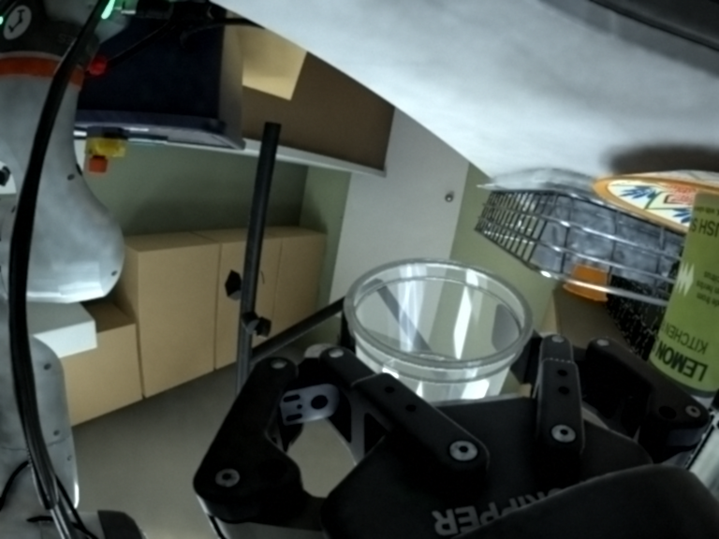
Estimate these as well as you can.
<question>How far does the colorful patterned plate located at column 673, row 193 sit from the gripper fingertips? Reply in plain English.</question>
<answer>Distance is 0.253 m.</answer>
<question>how far do I still have to push forward to be even with the dish drying rack located at column 568, row 182
Reply in plain English.</question>
<answer>0.183 m along the approach axis.</answer>
<question>Exercise: find the lateral displacement from the fingertips to the dish drying rack located at column 568, row 182. Reply in plain English.</question>
<answer>Maybe 0.194 m right.</answer>
<question>Tell me whether the dish drying rack located at column 568, row 182 is above or below the gripper axis in the wrist view, and how far. Reply in plain English.</question>
<answer>Looks like 0.066 m up.</answer>
